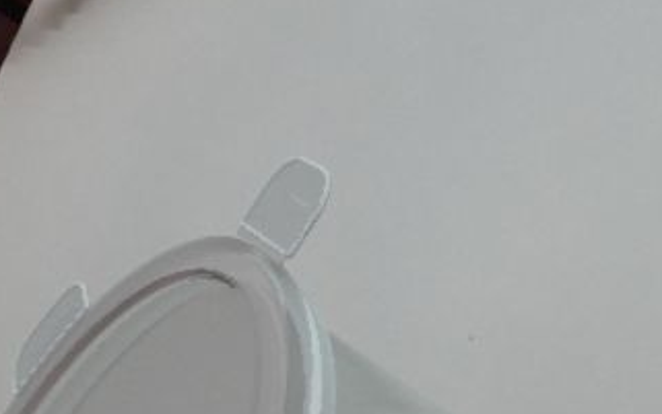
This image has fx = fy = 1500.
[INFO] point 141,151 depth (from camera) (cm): 73.8
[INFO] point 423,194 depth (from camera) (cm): 49.7
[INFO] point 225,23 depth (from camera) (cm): 74.1
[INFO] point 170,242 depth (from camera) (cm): 64.7
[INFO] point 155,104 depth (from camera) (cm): 75.9
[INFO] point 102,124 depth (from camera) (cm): 80.9
